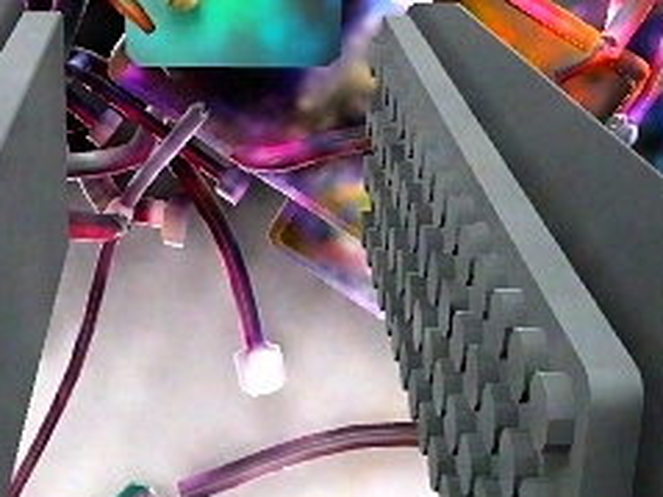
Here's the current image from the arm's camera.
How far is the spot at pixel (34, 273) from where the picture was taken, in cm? The camera is 9.0 centimetres from the spot at pixel (34, 273).
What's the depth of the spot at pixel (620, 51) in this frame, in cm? Looks like 11.7 centimetres.
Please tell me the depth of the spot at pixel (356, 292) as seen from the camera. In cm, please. Maybe 13.1 centimetres.
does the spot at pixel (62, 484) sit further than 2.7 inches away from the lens Yes
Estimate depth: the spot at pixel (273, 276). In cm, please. About 13.9 centimetres.
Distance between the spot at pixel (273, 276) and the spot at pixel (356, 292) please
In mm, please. That's roughly 12 millimetres.
